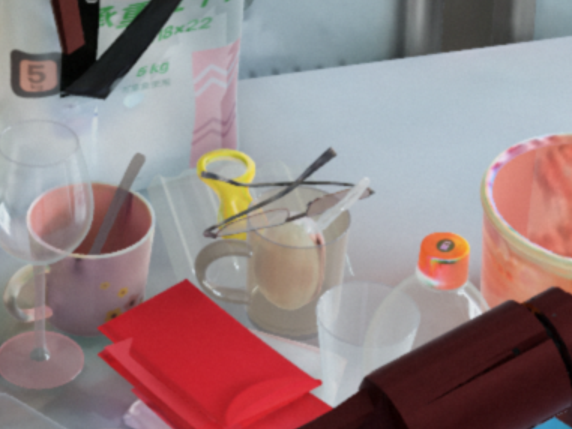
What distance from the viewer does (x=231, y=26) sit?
182.2cm

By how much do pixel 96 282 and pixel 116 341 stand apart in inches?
1.89

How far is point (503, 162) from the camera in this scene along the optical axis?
1726 mm

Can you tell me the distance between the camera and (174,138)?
6.112 ft

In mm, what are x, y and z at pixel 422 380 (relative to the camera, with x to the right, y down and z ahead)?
(70, 85, 1152)

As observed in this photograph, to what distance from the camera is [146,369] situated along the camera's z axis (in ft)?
5.378

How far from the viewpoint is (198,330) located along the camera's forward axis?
1677 millimetres

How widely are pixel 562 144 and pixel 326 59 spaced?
0.382m

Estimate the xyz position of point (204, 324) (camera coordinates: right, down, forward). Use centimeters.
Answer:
(-6.1, 8.3, 168.3)

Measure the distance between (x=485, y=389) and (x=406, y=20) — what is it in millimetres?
965

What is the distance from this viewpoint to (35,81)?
1.752 metres

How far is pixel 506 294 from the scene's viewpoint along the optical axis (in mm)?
1687

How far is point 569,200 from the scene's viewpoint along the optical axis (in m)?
1.783

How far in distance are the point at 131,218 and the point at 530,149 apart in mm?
315
